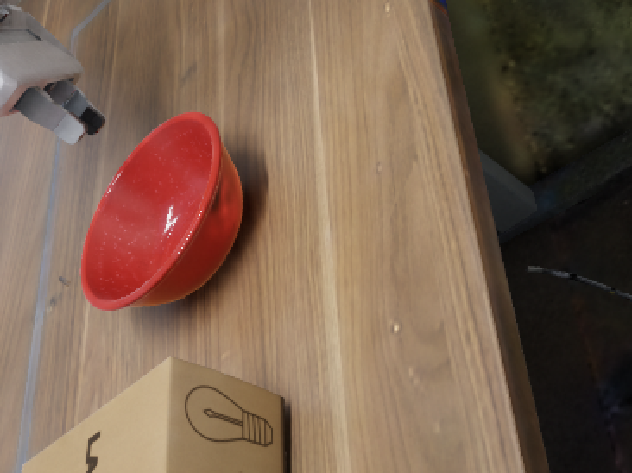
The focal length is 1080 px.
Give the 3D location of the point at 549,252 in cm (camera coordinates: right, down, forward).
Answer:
(38.7, 2.7, 177.1)

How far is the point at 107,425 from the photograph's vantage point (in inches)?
24.86

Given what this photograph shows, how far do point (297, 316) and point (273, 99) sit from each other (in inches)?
8.80

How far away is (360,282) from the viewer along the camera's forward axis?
0.663 meters

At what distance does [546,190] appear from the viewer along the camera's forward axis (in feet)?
5.907

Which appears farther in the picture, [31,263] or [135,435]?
[31,263]

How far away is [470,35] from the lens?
1594mm

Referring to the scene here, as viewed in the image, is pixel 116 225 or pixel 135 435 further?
pixel 116 225

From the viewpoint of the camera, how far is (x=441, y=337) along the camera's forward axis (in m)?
0.588

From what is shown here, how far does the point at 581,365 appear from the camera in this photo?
1.619 meters

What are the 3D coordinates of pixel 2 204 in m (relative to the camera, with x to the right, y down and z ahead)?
(-0.345, -0.035, 1.194)

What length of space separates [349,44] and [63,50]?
0.269 metres

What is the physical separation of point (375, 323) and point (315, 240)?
0.342ft

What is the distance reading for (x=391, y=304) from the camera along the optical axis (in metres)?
0.632

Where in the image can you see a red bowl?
[132, 230]

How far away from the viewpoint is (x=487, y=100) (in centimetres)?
169.1

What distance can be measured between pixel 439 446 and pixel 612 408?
3.491 feet

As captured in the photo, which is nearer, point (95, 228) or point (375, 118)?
point (375, 118)
